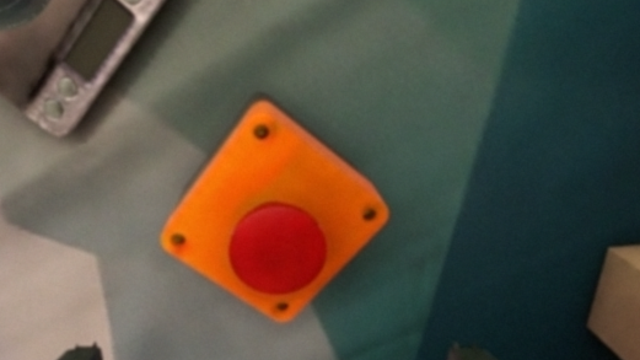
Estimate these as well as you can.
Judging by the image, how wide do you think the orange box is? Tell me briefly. I'd put it at 8.3 cm.
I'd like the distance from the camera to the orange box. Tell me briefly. 20.3 cm, roughly.
